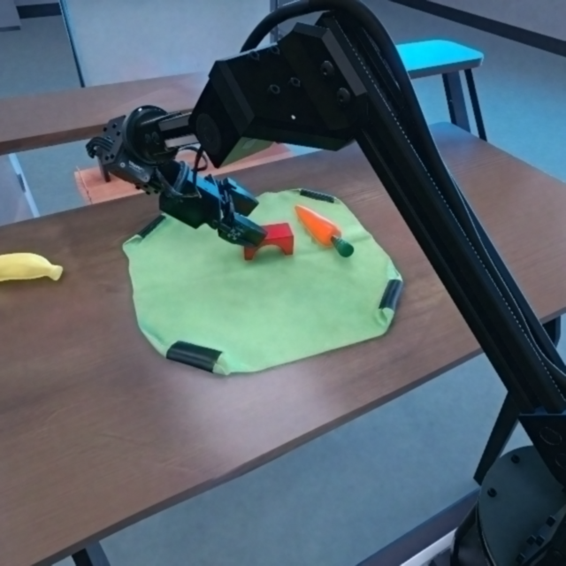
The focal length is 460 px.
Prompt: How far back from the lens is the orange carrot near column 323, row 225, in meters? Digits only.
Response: 0.568

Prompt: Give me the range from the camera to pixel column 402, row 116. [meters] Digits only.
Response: 0.206

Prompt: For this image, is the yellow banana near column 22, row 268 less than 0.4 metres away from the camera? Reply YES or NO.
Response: NO

